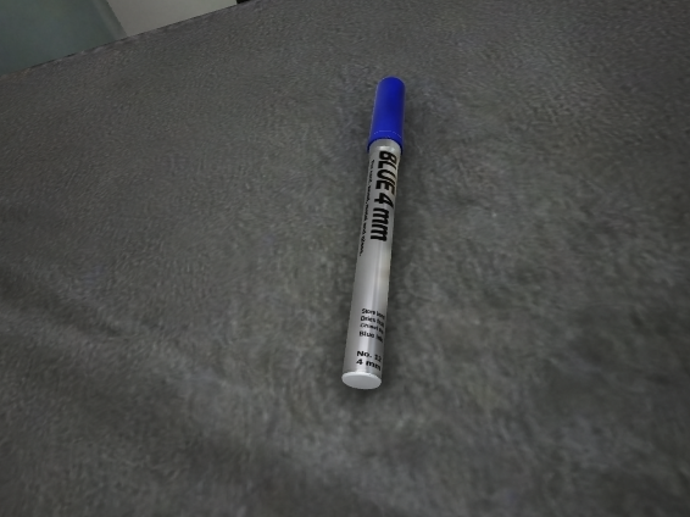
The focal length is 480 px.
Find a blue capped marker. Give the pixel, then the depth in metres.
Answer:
[373, 227], 0.195 metres

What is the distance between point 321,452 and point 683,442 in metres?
0.108

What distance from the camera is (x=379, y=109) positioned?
0.783 ft

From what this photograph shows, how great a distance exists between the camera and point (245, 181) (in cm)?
25.2

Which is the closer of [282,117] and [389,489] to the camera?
[389,489]

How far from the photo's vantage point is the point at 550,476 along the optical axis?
140 mm

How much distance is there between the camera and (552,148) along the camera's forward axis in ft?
0.725

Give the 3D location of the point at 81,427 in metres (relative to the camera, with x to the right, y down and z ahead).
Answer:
(-0.101, 0.065, 0.182)

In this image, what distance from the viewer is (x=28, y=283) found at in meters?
0.237

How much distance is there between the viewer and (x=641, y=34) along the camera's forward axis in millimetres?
258

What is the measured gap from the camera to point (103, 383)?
0.193m

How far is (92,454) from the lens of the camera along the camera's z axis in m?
0.175

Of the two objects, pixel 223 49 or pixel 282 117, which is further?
pixel 223 49

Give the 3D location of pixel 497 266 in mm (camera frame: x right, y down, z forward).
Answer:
(60, 3, 190)

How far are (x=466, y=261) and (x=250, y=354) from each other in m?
0.093

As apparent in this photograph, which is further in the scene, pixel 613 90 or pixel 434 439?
pixel 613 90

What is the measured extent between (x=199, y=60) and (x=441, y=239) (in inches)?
9.73

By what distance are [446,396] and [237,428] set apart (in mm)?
74
